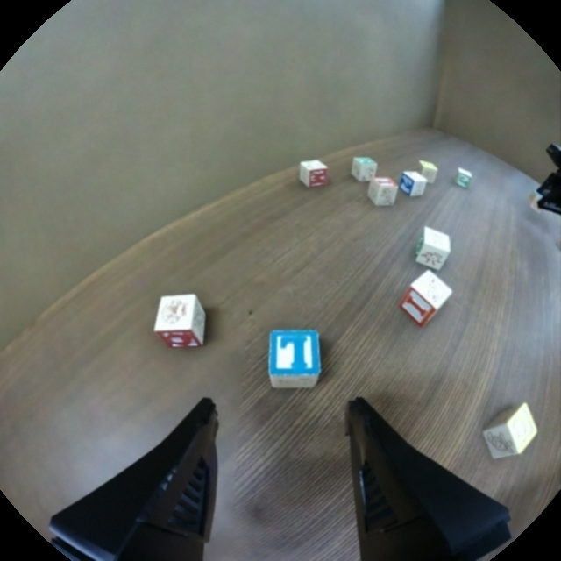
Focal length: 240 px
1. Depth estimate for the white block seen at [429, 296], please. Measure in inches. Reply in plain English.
From the viewpoint of this photo, the white block seen at [429, 296] is 6.5 in away.
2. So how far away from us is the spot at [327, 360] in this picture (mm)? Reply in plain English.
The camera is separated from the spot at [327, 360] by 168 mm.
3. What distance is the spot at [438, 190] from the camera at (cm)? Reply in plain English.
Seen from the camera, the spot at [438, 190] lies at a depth of 34.4 cm.
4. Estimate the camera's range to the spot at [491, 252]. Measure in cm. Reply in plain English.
The distance from the camera to the spot at [491, 252] is 24.1 cm.
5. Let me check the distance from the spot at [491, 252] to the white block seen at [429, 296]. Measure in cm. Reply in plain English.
In the real scene, the spot at [491, 252] and the white block seen at [429, 296] are separated by 19.6 cm, point to point.
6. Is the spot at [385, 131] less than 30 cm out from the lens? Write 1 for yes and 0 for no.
0
